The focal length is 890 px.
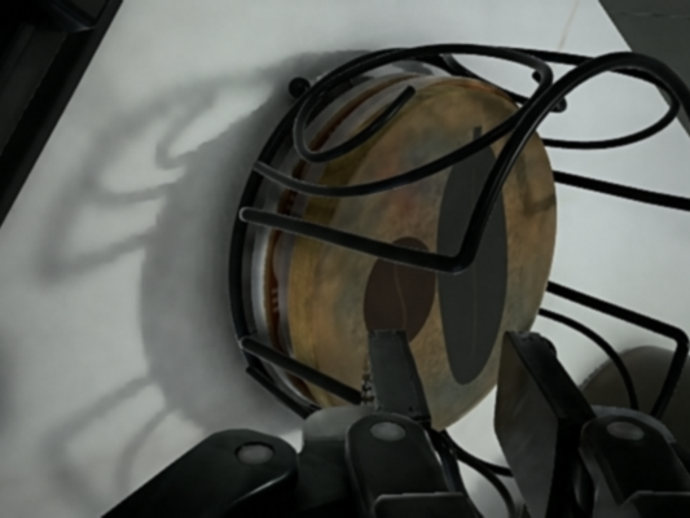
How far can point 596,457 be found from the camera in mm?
119

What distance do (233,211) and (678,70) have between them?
1.904 ft

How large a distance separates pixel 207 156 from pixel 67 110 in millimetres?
39

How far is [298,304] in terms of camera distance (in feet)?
0.696

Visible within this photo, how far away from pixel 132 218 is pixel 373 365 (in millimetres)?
88

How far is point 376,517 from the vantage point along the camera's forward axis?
3.86 inches

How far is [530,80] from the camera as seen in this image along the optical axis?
30.6cm

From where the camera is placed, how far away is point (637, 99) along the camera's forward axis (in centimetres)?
35.7

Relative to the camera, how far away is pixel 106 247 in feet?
0.695

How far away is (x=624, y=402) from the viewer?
36.8cm

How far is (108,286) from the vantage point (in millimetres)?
215

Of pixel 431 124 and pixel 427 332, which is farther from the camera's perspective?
pixel 427 332

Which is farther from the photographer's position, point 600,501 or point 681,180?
point 681,180

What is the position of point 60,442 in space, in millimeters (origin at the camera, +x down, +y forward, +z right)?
(44, 217, -69)

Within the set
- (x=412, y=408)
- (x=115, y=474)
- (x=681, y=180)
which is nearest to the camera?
(x=412, y=408)

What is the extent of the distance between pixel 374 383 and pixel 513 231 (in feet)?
0.397

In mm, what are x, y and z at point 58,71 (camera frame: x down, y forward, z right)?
(-39, 186, -59)
